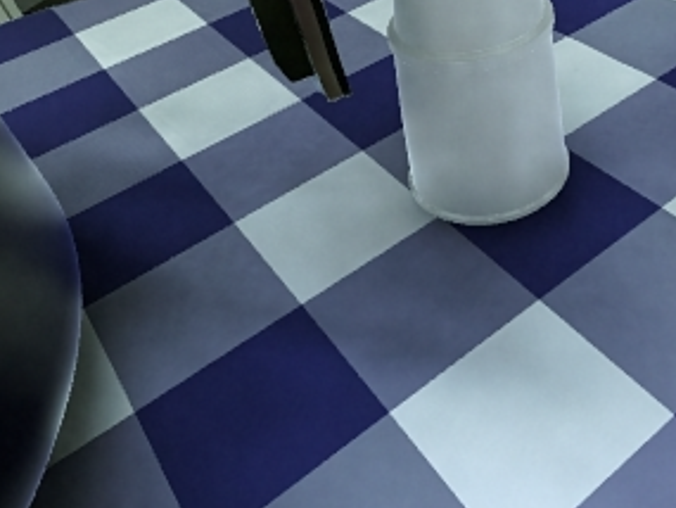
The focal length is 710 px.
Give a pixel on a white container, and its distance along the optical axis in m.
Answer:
(499,169), 0.171 m

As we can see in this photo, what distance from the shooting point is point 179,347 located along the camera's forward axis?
18.5 centimetres

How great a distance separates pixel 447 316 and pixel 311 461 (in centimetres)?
4.3

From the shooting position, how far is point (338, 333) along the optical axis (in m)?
0.174

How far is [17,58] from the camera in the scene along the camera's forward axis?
31.9cm

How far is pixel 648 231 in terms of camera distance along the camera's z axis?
0.167 meters

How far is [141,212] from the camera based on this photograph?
0.742ft

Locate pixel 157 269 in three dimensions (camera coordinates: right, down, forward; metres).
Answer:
(-0.045, 0.003, 0.207)

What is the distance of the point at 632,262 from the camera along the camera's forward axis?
16.3cm

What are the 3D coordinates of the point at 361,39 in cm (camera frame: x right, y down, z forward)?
(1.2, -8.2, 26.7)

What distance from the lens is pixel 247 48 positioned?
0.923 feet

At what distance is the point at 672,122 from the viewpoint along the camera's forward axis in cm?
19.2
